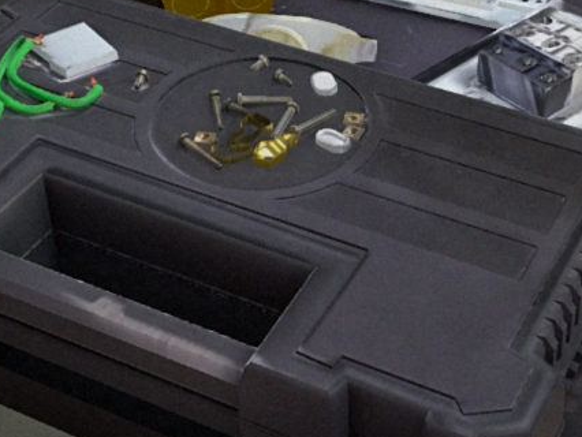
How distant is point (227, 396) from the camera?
1.499 ft

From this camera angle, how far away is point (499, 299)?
456 millimetres

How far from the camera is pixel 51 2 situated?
60.8 cm

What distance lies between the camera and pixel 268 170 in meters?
0.515

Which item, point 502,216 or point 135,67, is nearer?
point 502,216

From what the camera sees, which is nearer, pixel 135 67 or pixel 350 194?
pixel 350 194

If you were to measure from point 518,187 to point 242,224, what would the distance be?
0.348ft

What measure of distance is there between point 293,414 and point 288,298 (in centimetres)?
5.8

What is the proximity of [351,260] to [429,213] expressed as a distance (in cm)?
3.8

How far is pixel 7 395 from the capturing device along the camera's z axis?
532 millimetres

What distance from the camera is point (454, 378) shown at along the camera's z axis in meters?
0.429

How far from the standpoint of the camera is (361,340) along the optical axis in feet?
1.454

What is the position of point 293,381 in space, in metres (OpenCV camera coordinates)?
(0.001, 0.053, 0.435)

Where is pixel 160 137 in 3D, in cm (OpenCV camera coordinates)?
(-5.2, -3.3, 53.2)

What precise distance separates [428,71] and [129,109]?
172 mm

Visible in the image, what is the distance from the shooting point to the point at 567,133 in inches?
20.70

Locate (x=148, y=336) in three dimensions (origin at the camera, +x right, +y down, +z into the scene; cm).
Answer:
(-5.0, 4.1, 46.4)

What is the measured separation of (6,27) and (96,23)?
0.040m

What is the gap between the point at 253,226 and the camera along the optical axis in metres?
0.490

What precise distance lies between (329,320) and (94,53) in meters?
0.184
